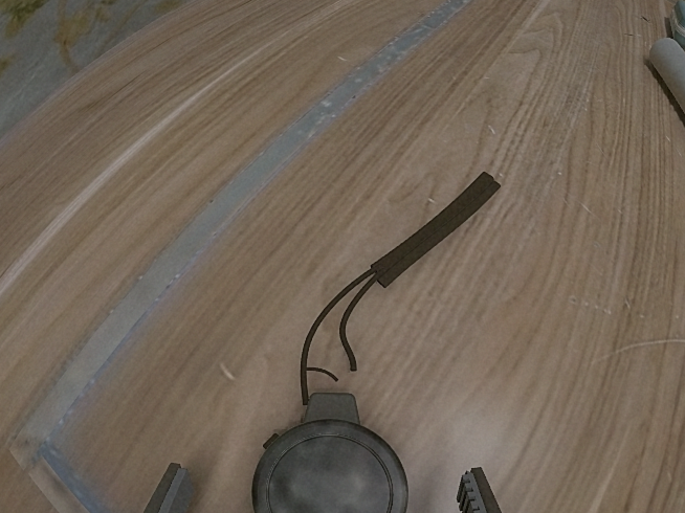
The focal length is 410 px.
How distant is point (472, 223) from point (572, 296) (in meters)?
0.069

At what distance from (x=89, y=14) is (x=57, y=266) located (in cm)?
25.4

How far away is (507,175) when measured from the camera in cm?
23.8

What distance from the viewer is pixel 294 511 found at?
13.2 cm

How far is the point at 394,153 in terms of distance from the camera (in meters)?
0.247

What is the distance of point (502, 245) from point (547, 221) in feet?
0.123

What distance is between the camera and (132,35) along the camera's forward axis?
1.164 feet

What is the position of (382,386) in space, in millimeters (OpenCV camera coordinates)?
(18, 57, 174)

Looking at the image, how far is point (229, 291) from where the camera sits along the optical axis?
199 millimetres

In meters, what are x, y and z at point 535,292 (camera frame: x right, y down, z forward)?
(0.101, 0.018, 0.197)

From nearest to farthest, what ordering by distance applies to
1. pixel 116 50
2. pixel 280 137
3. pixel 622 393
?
pixel 622 393 < pixel 280 137 < pixel 116 50

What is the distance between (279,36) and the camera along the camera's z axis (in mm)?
328

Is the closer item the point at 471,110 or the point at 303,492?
the point at 303,492

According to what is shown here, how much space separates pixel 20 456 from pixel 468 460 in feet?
0.735

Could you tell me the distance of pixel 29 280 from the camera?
0.203m

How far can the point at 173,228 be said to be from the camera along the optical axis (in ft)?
0.721

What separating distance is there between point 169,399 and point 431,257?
0.147 metres

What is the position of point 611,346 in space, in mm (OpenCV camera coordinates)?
(141, 46, 179)

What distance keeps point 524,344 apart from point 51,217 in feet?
0.973

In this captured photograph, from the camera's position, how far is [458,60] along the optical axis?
30.6 cm

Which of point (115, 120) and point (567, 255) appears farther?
point (115, 120)

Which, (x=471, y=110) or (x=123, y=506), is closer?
(x=123, y=506)

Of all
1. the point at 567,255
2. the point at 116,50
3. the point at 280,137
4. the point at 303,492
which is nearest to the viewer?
the point at 303,492
